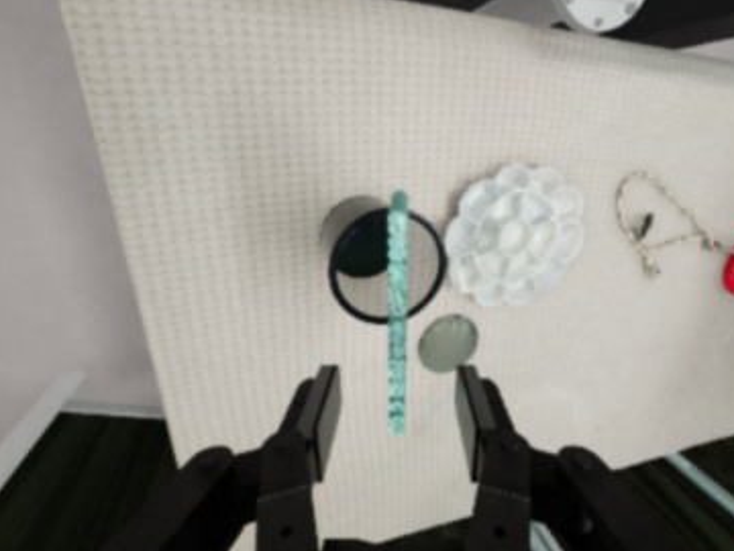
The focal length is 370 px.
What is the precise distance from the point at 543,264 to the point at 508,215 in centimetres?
7.3

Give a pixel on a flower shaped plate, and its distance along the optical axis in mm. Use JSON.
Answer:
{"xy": [500, 260], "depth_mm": 405}

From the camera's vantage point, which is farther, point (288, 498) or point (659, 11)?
point (659, 11)

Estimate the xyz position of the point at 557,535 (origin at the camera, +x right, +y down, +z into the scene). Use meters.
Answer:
(0.054, 0.072, 0.098)

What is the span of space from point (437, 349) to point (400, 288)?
0.907 feet

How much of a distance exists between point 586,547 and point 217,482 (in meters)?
0.097

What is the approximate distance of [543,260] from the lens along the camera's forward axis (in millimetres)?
403

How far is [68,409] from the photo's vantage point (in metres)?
0.965

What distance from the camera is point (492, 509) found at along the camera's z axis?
0.079 metres

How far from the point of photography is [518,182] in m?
0.373

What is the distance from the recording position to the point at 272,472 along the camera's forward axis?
0.328ft

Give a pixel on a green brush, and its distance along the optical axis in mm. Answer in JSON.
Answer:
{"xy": [394, 254], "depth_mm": 166}

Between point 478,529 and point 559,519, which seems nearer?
point 478,529

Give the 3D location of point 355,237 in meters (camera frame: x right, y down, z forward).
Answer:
(-0.006, -0.036, 0.359)

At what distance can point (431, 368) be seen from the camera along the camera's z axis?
17.05 inches

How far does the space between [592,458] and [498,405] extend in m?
0.034

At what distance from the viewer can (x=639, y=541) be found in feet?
0.243

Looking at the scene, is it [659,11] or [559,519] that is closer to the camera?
[559,519]

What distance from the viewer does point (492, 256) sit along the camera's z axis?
0.400 m
